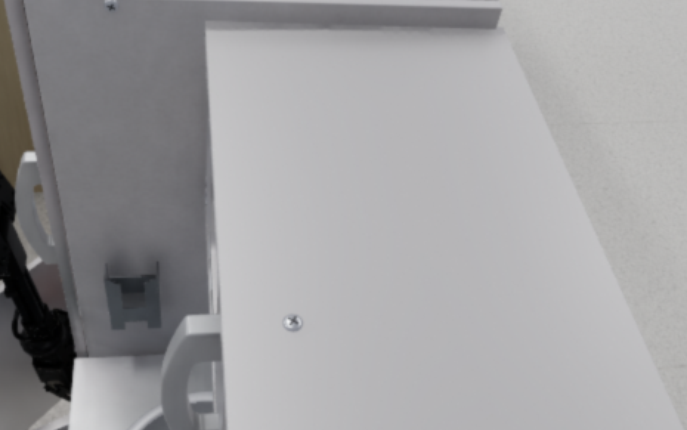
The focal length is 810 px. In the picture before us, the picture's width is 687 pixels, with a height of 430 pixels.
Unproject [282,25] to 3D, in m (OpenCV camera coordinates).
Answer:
(-0.037, -0.115, 0.497)

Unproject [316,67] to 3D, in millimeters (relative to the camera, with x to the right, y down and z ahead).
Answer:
(-16, -86, 475)

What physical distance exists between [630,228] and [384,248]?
1.361 meters

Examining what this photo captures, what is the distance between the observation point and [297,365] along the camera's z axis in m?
0.340

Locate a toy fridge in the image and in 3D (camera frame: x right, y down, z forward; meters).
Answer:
(33, 166), at (-0.230, -0.036, 0.602)

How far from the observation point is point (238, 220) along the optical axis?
389 millimetres

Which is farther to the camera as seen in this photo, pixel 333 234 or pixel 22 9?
pixel 22 9

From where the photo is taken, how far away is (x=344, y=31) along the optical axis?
502mm

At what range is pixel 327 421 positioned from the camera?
0.325m

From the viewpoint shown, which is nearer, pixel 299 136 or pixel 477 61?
pixel 299 136

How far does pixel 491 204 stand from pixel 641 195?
139.5 centimetres

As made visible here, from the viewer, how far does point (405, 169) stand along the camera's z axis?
427mm

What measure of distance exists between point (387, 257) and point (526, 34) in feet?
5.831

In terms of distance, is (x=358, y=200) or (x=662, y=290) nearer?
(x=358, y=200)

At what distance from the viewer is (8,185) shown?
76.5cm

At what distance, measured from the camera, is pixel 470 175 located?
1.414 feet

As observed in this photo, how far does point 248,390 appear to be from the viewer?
32.9cm

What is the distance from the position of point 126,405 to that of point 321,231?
0.406 metres
